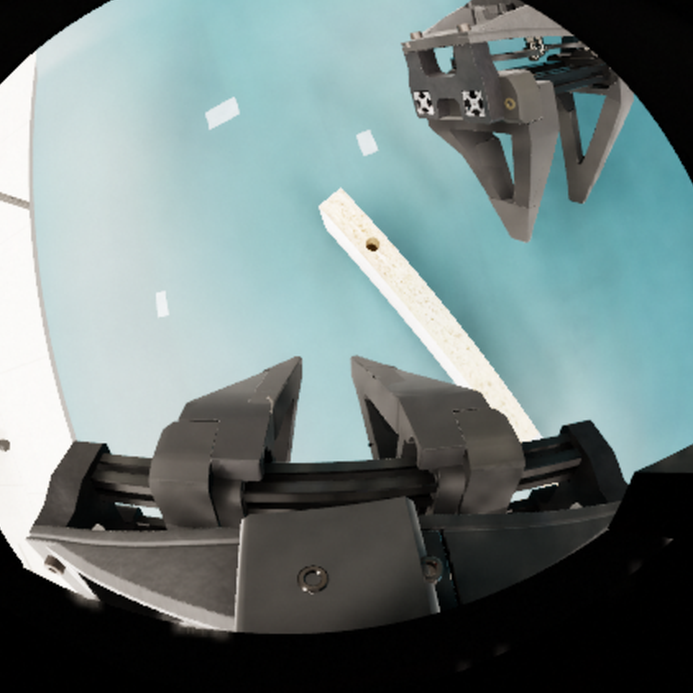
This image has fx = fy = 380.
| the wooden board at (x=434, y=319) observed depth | 20 cm. |
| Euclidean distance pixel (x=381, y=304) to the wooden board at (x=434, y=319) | 6 cm. |
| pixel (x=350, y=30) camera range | 23 cm. |
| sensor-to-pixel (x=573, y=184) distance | 20 cm. |
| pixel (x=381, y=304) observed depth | 25 cm. |
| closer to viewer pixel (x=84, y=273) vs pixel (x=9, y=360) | Pixel (x=84, y=273). |
